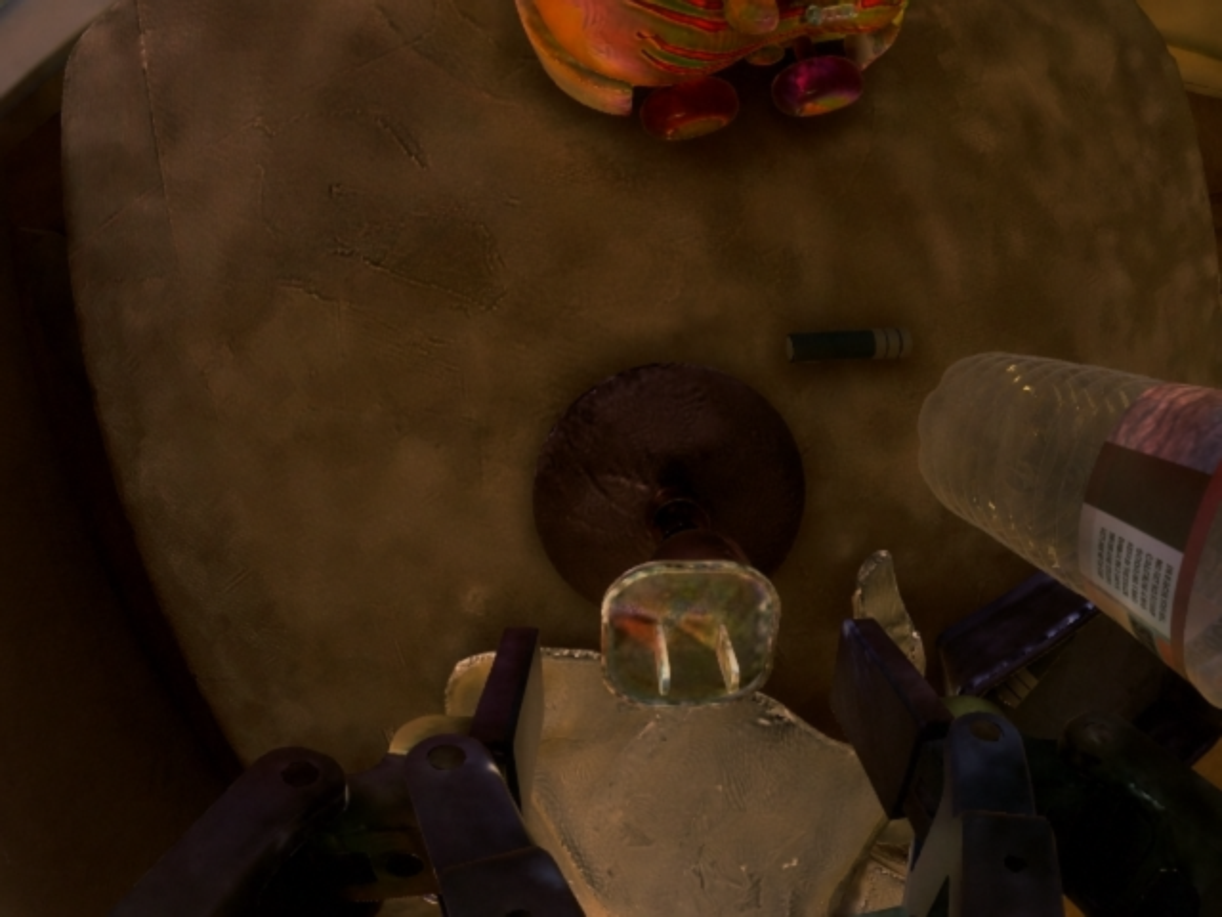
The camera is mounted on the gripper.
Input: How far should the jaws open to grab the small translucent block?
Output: 3.6 cm.
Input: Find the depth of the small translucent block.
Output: 12.0 cm.
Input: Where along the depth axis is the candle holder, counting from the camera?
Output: 19.3 cm.
